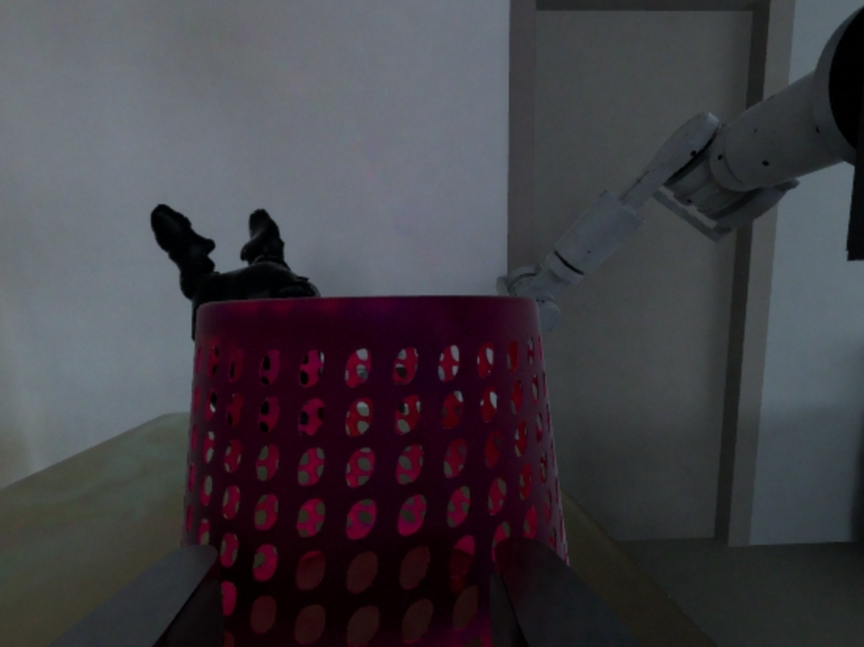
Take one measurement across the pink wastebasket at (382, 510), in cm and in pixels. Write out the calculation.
Real size ≈ 17.5 cm
Edge pixels: (184, 510), (561, 510)
Apparent size = 561 − 184 = 377 px
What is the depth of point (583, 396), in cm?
146.3
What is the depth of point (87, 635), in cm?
9.7
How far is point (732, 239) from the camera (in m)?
1.41
